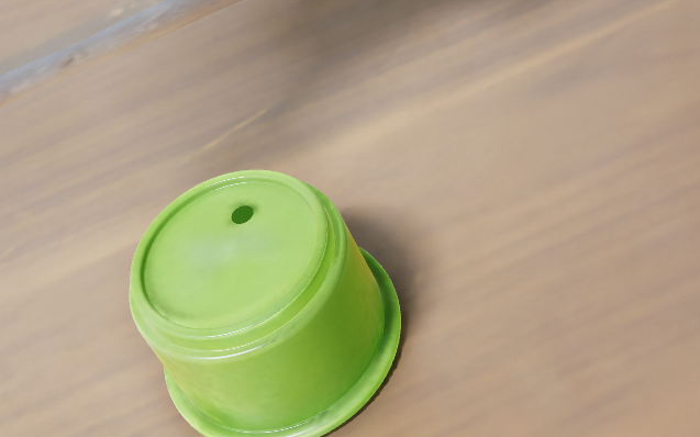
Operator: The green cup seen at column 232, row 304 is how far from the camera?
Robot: It's roughly 152 mm from the lens.
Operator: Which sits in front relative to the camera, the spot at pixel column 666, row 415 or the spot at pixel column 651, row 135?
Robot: The spot at pixel column 666, row 415 sits closer.
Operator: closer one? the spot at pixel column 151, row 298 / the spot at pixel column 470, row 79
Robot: The spot at pixel column 151, row 298 is closer to the camera.
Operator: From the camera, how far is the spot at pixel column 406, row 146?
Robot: Roughly 207 mm from the viewpoint.
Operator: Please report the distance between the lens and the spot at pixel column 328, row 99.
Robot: I'd estimate 225 mm.
